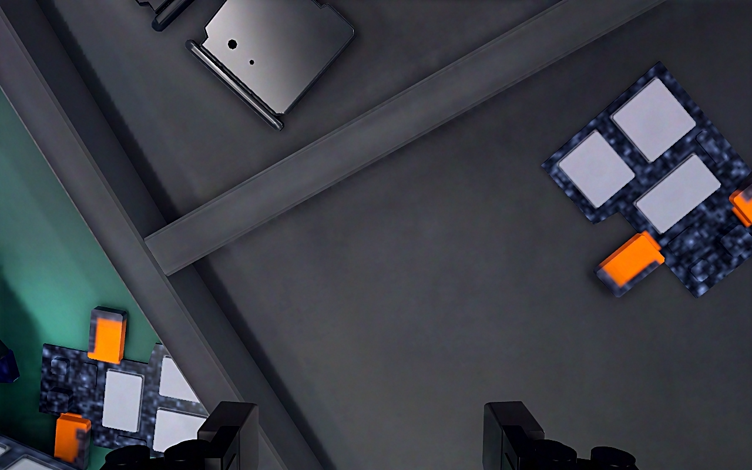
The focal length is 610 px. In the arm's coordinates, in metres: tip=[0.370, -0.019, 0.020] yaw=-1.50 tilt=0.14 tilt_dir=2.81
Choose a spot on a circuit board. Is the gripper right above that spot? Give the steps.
Circuit board: at (683, 222)
Spot straight below the gripper: (384, 318)
Offset right in the picture ≈ 0.099 m
Offset up in the picture ≈ 0.036 m
Picture right, in the arm's axes = (cos(yaw), sin(yaw)) = (cos(-1.50), sin(-1.50)) = (0.071, -0.997)
Picture up, in the arm's axes = (-sin(yaw), cos(yaw)) = (0.997, 0.071)
Move = offset right × picture right + offset up × picture up = 0.099 × (0.071, -0.997) + 0.036 × (0.997, 0.071) = (0.043, -0.096) m
Target = tip + move = (0.370, -0.019) + (0.043, -0.096) = (0.413, -0.115) m
Length of the move = √(0.043² + (-0.096)²) = 0.105 m
Lined up (within 0.02 m)? 0.105 ≥ 0.02, so no
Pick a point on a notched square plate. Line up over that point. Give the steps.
Notched square plate: at (270, 28)
Spot straight below the gripper: (384, 318)
Offset right in the picture ≈ -0.036 m
Offset up in the picture ≈ 0.097 m
Picture right, in the arm's axes = (cos(yaw), sin(yaw)) = (cos(-1.50), sin(-1.50)) = (0.071, -0.997)
Picture up, in the arm's axes = (-sin(yaw), cos(yaw)) = (0.997, 0.071)
Move = offset right × picture right + offset up × picture up = -0.036 × (0.071, -0.997) + 0.097 × (0.997, 0.071) = (0.094, 0.043) m
Target = tip + move = (0.370, -0.019) + (0.094, 0.043) = (0.464, 0.024) m
Length of the move = √(0.094² + 0.043²) = 0.103 m
Lined up before the move (within 0.02 m)? 0.103 ≥ 0.02, so no
